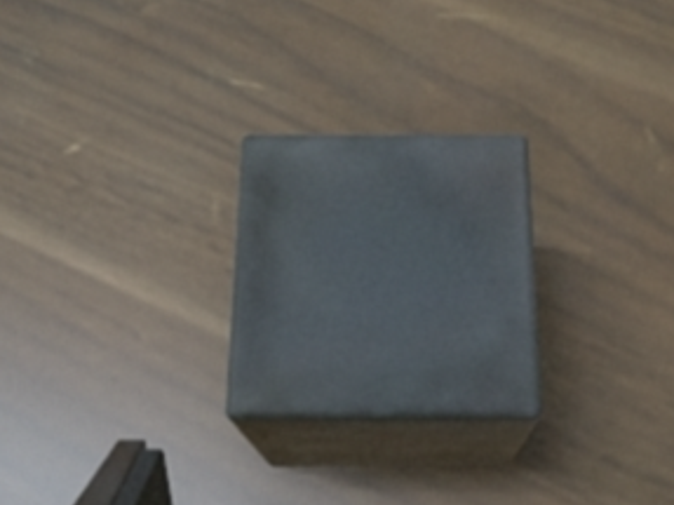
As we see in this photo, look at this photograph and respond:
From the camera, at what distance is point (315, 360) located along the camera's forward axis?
0.147 meters

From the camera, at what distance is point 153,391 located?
197mm

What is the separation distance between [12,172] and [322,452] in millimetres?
112

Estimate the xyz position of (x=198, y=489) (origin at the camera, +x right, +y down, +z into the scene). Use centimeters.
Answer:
(-3.1, 5.3, 18.7)

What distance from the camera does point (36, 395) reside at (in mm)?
199

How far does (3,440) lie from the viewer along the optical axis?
7.68 inches

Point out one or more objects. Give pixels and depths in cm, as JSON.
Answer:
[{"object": "gray block", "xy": [325, 306], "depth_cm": 15.1}]

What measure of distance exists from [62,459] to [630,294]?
5.40 inches

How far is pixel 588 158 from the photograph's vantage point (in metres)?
0.214

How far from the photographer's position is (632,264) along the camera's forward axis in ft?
0.659

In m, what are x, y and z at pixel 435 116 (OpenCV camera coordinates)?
(0.026, -0.034, 0.222)

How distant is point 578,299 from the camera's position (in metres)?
0.198

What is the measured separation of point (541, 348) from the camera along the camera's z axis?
19.4cm
